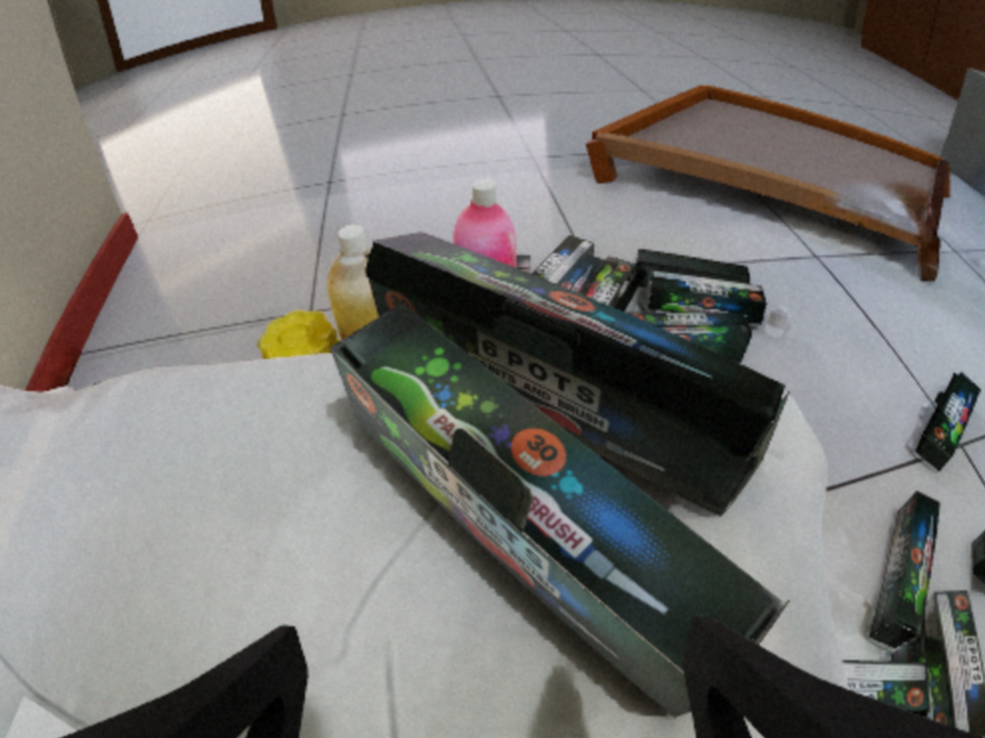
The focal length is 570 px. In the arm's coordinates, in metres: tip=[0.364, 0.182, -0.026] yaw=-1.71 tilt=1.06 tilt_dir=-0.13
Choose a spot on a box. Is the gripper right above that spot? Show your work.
Box: pixel (415, 377)
Where the gripper would land: (499, 707)
Offset right in the picture ≈ -0.024 m
Offset up in the picture ≈ 0.095 m
Picture right, in the arm's axes = (cos(yaw), sin(yaw)) = (cos(-1.71), sin(-1.71)) = (-0.139, -0.990)
Picture up, in the arm's axes = (-sin(yaw), cos(yaw)) = (0.990, -0.139)
Move = offset right × picture right + offset up × picture up = -0.024 × (-0.139, -0.990) + 0.095 × (0.990, -0.139) = (0.097, 0.011) m
Target = tip + move = (0.364, 0.182) + (0.097, 0.011) = (0.461, 0.193) m
Length of the move = √(0.097² + 0.011²) = 0.098 m
Lined up (within 0.02 m)? 0.098 ≥ 0.02, so no
